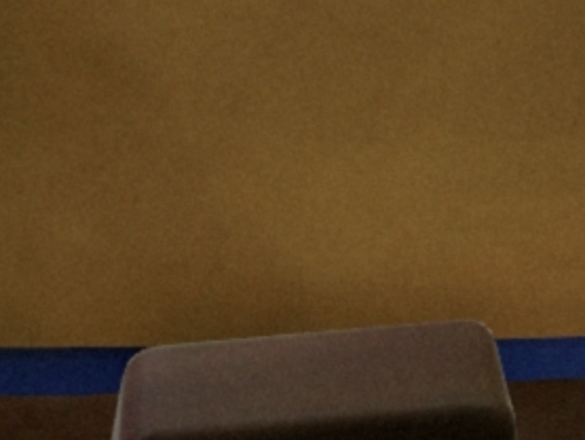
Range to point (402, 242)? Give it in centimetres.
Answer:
15.6 cm.
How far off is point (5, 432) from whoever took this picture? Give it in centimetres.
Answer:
19.8 cm.
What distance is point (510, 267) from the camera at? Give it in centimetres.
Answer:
15.7 cm.
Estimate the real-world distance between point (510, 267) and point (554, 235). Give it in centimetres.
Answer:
0.6 cm.
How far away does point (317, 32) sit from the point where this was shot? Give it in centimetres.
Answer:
15.4 cm.
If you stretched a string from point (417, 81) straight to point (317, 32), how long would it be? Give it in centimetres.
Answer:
1.3 cm.
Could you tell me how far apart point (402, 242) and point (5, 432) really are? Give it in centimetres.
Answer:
7.5 cm.
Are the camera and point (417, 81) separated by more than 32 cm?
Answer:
No.
